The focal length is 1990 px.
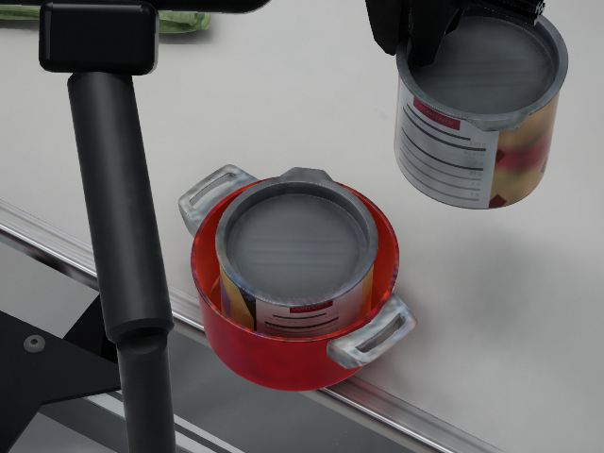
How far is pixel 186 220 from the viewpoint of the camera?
0.85 metres

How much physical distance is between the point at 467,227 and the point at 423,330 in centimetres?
6.1

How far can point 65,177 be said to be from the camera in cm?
92.1

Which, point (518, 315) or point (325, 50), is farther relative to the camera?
point (325, 50)

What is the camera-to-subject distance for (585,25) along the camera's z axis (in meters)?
0.98

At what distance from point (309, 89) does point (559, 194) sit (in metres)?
0.13

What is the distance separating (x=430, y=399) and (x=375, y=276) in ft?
0.20

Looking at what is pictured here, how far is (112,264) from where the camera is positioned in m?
0.46

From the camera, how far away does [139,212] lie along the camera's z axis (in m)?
0.47

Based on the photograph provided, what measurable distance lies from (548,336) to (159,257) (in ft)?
1.40

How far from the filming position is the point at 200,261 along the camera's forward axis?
84.6 centimetres

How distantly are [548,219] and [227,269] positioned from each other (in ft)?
0.56

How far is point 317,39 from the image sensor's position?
0.98 meters

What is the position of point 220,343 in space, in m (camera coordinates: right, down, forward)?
(-0.034, 0.049, 0.838)

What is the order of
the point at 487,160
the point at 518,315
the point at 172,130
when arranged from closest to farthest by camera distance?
the point at 487,160, the point at 518,315, the point at 172,130

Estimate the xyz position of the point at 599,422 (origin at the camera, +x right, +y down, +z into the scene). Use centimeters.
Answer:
(12.6, 8.3, 84.1)

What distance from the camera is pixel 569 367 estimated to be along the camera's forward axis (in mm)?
858

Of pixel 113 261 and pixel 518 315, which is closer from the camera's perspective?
pixel 113 261

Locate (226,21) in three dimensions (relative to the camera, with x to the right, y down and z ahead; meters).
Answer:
(-0.037, -0.101, 0.983)

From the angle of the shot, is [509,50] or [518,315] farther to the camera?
[518,315]

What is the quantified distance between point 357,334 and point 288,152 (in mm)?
145

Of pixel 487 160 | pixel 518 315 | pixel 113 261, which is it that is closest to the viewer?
pixel 113 261

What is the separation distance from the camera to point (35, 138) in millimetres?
935
